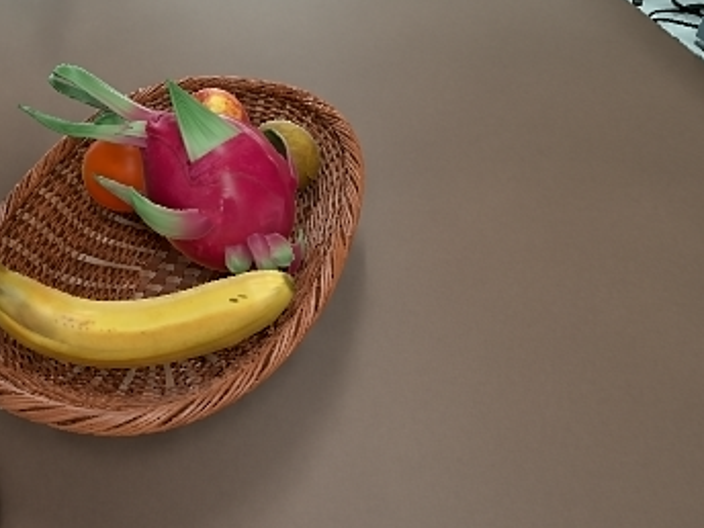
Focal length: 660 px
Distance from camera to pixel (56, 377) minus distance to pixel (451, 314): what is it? -3.0 inches
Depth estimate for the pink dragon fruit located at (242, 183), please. 16.2 inches
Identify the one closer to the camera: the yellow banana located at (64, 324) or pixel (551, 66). the yellow banana located at (64, 324)
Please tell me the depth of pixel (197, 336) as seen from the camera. 15.5 inches
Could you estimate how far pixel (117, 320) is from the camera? 15.5 inches
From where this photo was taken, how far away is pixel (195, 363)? 16.9 inches
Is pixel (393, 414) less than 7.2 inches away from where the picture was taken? no
